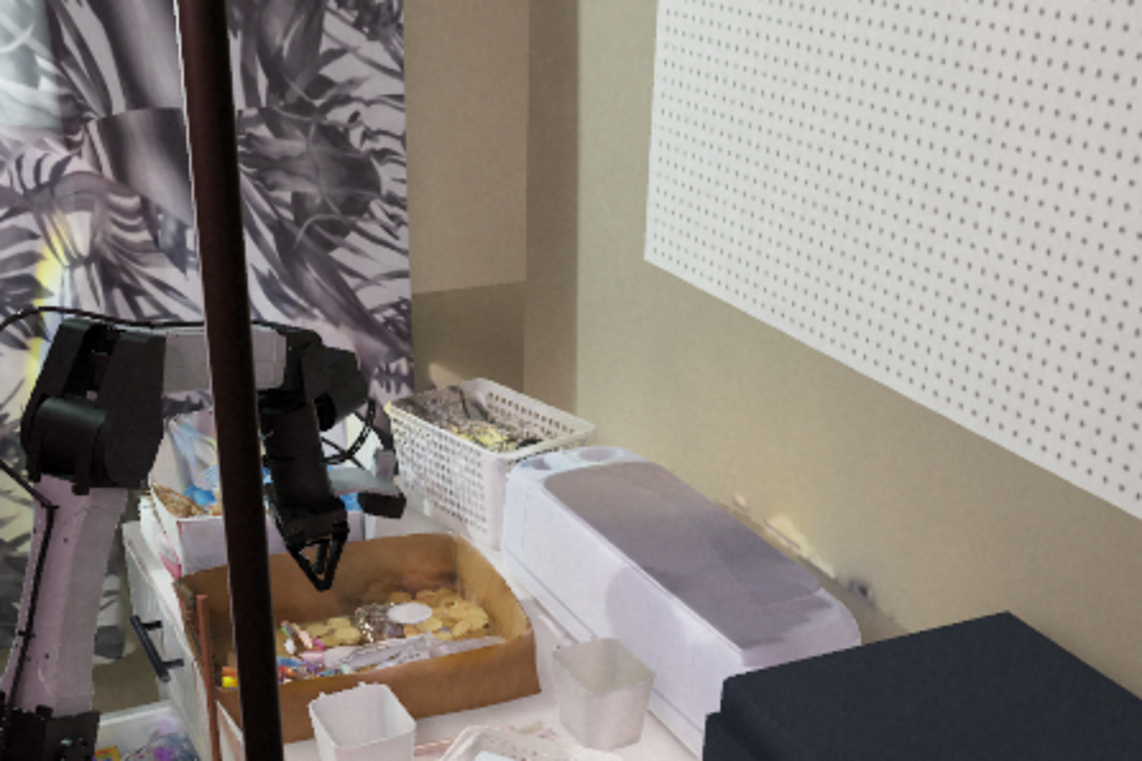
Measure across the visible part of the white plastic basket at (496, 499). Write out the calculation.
True size ≈ 21.0 cm
Opposite edges: (435, 520), (508, 388)
Size in pixels = √((508 - 435)² + (520 - 388)²) = 151 px
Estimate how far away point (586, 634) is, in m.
1.63
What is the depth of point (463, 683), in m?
1.51
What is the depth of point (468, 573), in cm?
172.1
